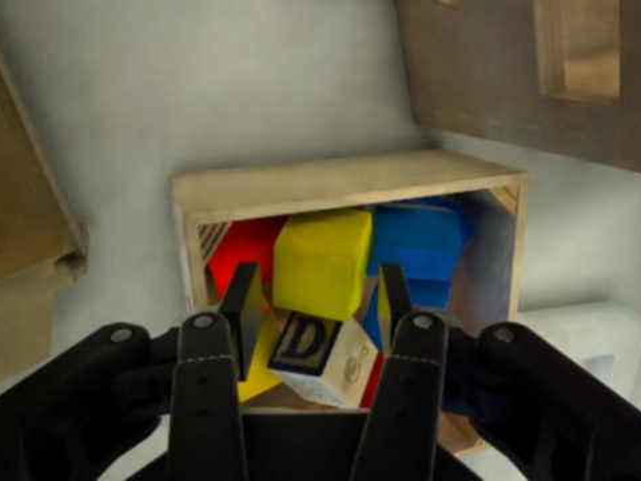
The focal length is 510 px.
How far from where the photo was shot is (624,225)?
1.006ft

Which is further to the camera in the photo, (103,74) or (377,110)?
(377,110)

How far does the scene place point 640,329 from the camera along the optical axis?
0.30m

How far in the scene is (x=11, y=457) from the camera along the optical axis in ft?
0.28

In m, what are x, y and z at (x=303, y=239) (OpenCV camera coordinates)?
(-0.006, 0.000, 0.177)

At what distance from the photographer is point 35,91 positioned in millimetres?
187

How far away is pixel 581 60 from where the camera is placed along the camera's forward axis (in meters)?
0.24

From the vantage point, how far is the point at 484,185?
0.19 meters

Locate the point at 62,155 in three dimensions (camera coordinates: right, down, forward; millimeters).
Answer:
(-98, -32, 196)

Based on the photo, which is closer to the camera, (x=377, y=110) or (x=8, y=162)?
(x=8, y=162)

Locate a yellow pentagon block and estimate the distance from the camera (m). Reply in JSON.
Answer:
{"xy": [322, 253], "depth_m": 0.172}

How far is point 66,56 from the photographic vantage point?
18.7cm

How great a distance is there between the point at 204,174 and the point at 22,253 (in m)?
0.07

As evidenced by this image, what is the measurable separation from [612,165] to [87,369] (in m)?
0.14

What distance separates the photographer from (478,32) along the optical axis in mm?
173

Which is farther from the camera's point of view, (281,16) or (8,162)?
(281,16)

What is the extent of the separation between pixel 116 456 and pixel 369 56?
181mm

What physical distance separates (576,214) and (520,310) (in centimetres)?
6.5
